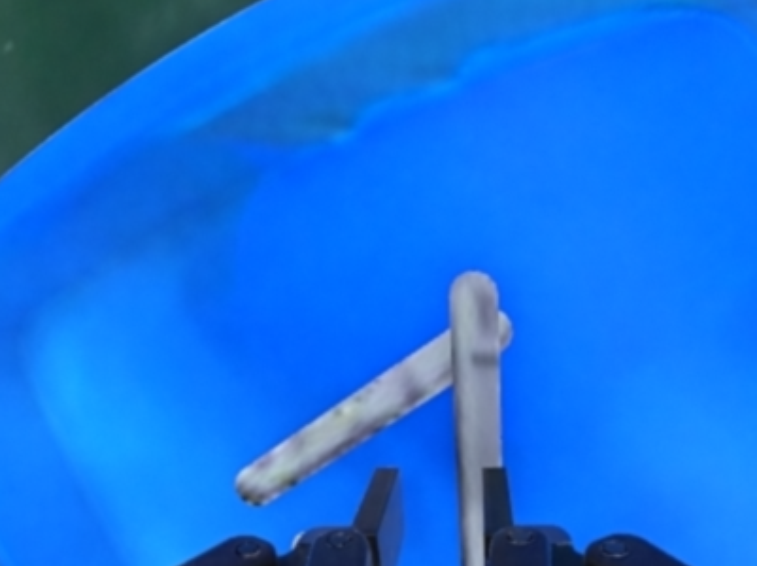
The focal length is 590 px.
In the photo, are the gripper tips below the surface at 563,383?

yes

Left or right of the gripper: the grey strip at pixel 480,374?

right

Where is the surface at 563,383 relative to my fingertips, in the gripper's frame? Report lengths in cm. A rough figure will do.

right 3, then up 3, then forward 1

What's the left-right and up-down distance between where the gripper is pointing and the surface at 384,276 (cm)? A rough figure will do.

left 2, then up 6

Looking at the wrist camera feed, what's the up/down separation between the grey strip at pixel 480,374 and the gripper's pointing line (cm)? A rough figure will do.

up 3

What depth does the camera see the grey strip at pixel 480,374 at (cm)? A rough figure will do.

16

